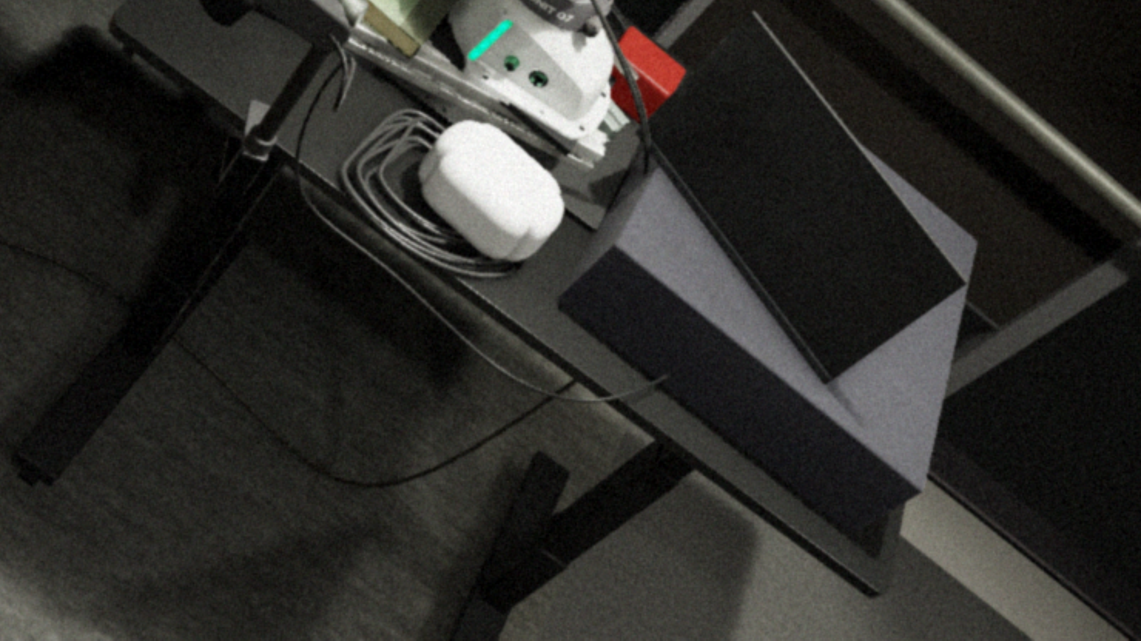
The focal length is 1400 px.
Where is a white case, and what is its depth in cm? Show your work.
Location: (521, 218)
Opposite edges: (435, 141), (545, 240)
Apparent size = sqrt((545 - 435)**2 + (240 - 141)**2) = 148 px
Actual size ~ 15.7 cm
Distance = focal length * actual size / apparent size = 1400 * 15.7 / 148 = 148.5 cm
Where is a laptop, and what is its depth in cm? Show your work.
Location: (765, 208)
Opposite edges: (692, 73), (897, 333)
Apparent size = sqrt((897 - 692)**2 + (333 - 73)**2) = 331 px
Actual size ~ 35.4 cm
Distance = focal length * actual size / apparent size = 1400 * 35.4 / 331 = 149.7 cm
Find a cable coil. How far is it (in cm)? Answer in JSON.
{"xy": [401, 144], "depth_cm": 154.9}
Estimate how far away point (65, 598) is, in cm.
201.7
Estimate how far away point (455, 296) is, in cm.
276.9
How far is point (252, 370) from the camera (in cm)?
241.0
